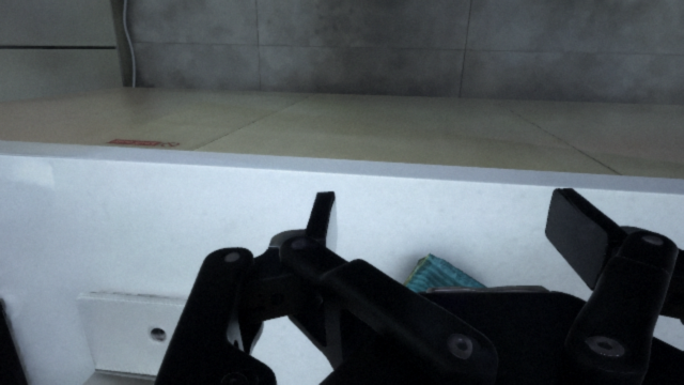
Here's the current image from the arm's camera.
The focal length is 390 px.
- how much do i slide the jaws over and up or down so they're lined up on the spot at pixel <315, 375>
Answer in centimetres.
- 7.6 cm left; 29.2 cm down
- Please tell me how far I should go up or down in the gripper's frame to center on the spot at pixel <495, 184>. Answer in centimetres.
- 5.9 cm down
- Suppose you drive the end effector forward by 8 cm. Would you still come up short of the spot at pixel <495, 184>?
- yes
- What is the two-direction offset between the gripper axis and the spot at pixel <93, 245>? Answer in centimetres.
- 31.5 cm left; 15.4 cm down
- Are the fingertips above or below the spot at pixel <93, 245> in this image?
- above
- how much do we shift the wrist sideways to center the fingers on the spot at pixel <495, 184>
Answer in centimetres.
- 8.3 cm right
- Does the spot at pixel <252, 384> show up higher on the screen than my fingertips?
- no
